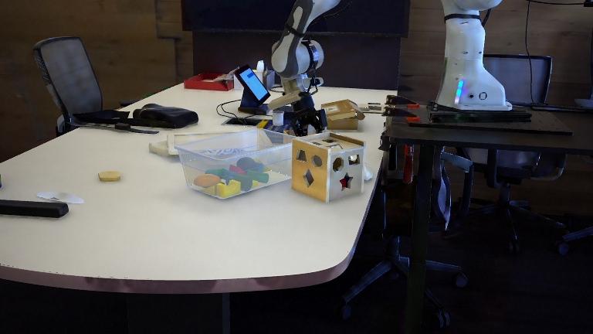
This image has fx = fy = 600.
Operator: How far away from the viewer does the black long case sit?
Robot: Approximately 1.39 meters.
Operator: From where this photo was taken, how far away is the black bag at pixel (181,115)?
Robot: Approximately 2.30 meters.
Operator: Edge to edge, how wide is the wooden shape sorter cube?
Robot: Approximately 0.19 meters.
